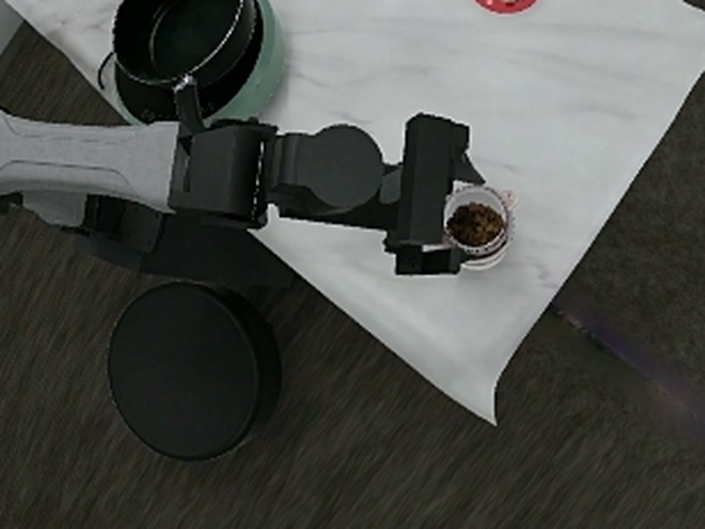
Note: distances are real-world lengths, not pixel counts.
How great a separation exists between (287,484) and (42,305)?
0.972m

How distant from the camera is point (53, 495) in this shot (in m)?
1.706

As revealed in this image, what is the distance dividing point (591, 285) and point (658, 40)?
2.608 ft

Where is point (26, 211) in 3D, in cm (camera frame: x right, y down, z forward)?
(-111.3, -16.5, 179.1)

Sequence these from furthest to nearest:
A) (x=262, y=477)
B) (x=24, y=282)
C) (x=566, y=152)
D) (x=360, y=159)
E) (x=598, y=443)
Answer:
(x=24, y=282) > (x=262, y=477) > (x=598, y=443) > (x=566, y=152) > (x=360, y=159)

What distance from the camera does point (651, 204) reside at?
1361 millimetres

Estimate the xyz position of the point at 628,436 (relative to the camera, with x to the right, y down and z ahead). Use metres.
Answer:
(0.688, 0.447, 1.336)

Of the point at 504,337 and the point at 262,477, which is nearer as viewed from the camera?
the point at 504,337

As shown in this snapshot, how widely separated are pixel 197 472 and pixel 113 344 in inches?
17.72

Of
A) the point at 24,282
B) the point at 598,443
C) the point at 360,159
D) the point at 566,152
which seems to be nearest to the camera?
the point at 360,159

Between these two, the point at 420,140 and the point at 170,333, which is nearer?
the point at 420,140

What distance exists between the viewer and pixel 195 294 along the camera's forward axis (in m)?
1.380

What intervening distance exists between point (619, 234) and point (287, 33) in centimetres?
98.7

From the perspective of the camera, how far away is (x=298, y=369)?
153.9cm

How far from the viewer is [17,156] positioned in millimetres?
406

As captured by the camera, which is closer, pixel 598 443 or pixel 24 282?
pixel 598 443

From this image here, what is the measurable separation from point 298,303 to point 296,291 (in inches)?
1.21

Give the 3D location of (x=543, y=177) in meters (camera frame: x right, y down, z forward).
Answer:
(0.247, -0.113, 0.730)

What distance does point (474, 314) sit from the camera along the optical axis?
2.425 ft

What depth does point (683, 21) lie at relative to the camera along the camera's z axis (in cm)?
69.3

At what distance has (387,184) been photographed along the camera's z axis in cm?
44.8

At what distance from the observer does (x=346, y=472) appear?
1.493m

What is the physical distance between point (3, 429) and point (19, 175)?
1788 millimetres
